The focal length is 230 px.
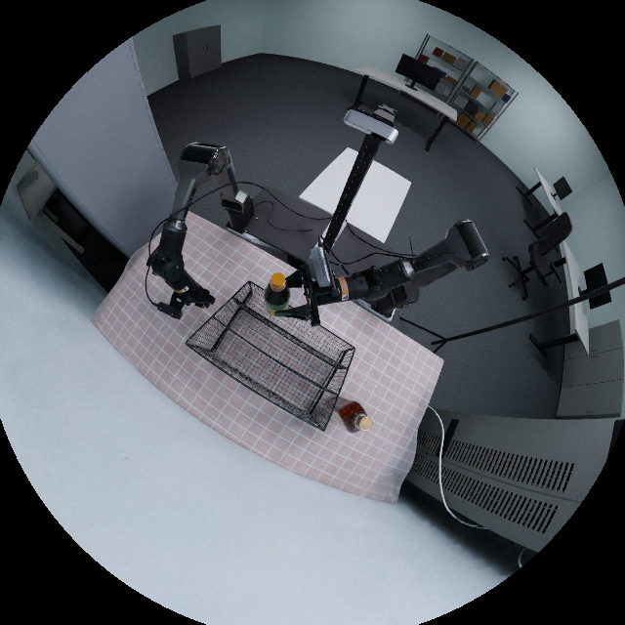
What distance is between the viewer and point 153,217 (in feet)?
3.178

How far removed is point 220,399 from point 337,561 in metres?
0.548

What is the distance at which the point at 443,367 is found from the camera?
1.596m

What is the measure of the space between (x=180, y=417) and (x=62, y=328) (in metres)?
0.450

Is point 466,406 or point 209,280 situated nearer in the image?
point 209,280

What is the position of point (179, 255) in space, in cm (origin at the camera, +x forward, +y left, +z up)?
(42.3, 28.8, 12.4)

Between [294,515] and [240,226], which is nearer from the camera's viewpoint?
[294,515]

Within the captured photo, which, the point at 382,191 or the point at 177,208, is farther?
the point at 382,191

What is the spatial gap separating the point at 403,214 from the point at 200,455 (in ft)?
7.525

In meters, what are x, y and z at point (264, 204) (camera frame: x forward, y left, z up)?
(0.804, 0.188, 0.420)

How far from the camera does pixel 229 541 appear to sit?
190mm

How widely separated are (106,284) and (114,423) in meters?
1.720

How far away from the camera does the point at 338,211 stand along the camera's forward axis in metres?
0.547

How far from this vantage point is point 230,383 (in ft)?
2.127

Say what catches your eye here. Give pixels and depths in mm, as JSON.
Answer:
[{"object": "small seasoning bottle", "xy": [275, 288], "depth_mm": 409}]

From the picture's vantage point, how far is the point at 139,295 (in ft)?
2.159

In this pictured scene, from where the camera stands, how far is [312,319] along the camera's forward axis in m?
0.488

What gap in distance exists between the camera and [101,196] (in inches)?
22.52
